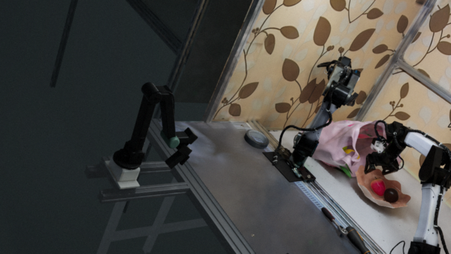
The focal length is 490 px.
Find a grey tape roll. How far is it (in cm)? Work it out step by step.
Pixel: (265, 142)
Opposite edges: (245, 133), (267, 145)
Span in the image = √((267 - 245)² + (145 - 133)²) = 25 px
Physical span ≈ 10.2 cm
Distance = focal length · physical span / span in the image = 490 · 10.2 / 25 = 199.9 cm
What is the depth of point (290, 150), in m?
2.07
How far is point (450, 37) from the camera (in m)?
2.27
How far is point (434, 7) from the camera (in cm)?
232.8
